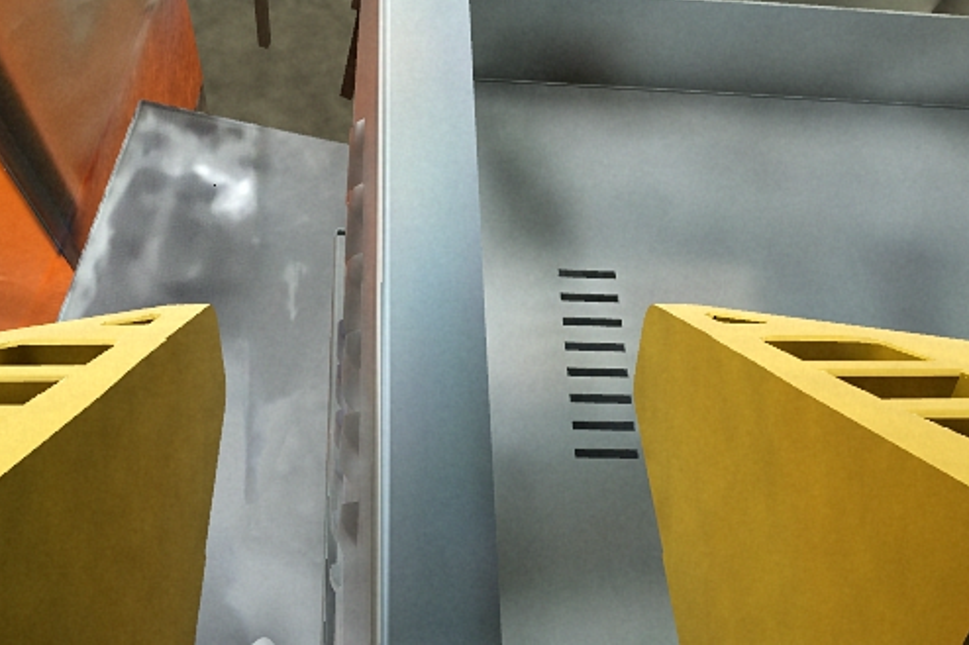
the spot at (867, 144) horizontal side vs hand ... right
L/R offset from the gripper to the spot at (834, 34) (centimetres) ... right by 11.0
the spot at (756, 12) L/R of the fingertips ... right
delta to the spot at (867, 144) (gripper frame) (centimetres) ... right by 13.0 / down by 2.6 / forward by 13.5
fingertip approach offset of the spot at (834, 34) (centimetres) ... 13.1
